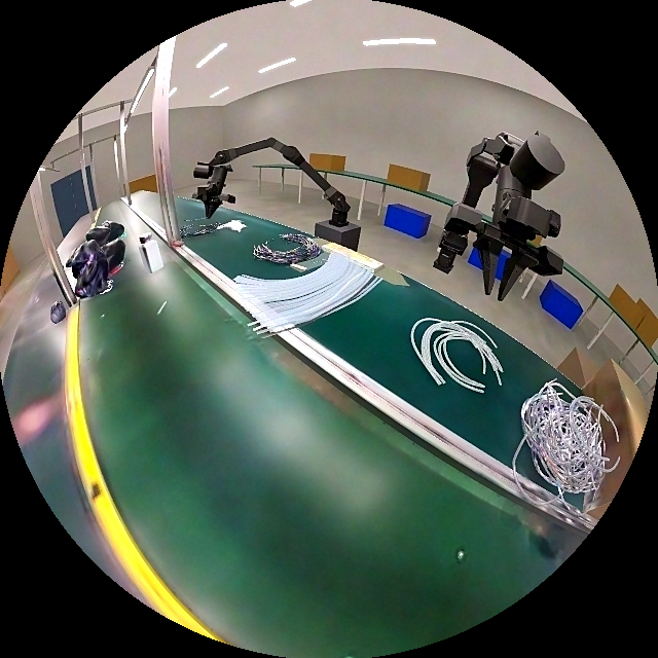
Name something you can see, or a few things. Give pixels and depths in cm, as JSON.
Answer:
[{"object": "aluminium rail", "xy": [498, 477], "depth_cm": 21.8}]

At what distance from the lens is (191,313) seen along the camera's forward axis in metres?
0.44

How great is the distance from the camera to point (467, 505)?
0.21m

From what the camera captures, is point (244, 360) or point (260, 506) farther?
point (244, 360)

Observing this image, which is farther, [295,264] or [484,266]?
[295,264]

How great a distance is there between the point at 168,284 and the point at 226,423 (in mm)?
450

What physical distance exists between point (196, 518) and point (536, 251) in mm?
557

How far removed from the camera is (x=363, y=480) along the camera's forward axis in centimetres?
24.5

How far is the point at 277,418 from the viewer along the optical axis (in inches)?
11.76

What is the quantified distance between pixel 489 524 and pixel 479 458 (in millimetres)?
113

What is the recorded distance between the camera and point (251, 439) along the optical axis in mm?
271

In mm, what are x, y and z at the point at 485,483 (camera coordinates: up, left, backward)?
(-227, -230, -224)

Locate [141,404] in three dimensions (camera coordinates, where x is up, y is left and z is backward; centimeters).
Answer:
(-12.3, 30.6, -26.9)

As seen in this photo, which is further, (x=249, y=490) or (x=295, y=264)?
(x=295, y=264)

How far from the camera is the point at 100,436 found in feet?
0.68

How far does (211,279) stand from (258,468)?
44.0cm

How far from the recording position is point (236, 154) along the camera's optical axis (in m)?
0.61

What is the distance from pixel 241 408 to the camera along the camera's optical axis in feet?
0.99
